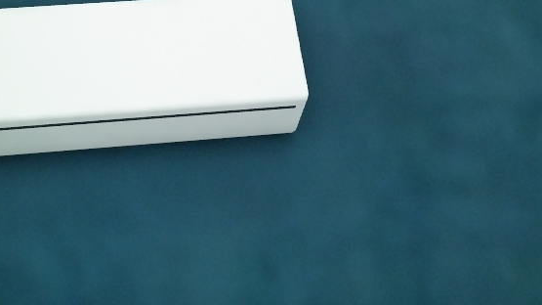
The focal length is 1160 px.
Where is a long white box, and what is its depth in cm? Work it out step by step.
Position in the image: (160, 63)
Opposite edges: (105, 3), (114, 146)
Size in the image = sqrt((114 - 105)**2 + (146 - 3)**2) = 143 px
True size ~ 3.6 cm
Depth = focal length * true size / size in the image = 1160 * 3.6 / 143 = 29.2 cm
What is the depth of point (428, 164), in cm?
30.4
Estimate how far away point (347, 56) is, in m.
0.32
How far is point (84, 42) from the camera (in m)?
0.28
